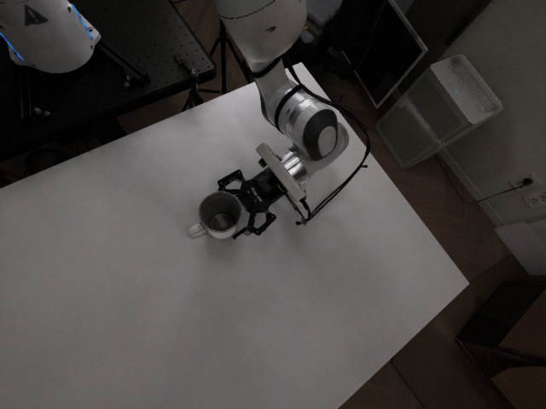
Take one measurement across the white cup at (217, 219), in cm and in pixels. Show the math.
Actual span ≈ 8.1 cm
Edge pixels: (198, 210), (236, 228)
Span in the image = √((236 − 198)² + (228 − 210)²) = 42 px
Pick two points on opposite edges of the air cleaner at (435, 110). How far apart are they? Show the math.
Actual span ≈ 37.5 cm
Edge pixels: (416, 80), (454, 140)
Span in the image = √((454 − 416)² + (140 − 80)²) = 71 px
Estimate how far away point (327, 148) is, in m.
0.526
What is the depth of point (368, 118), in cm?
173.7
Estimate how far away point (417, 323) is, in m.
0.642
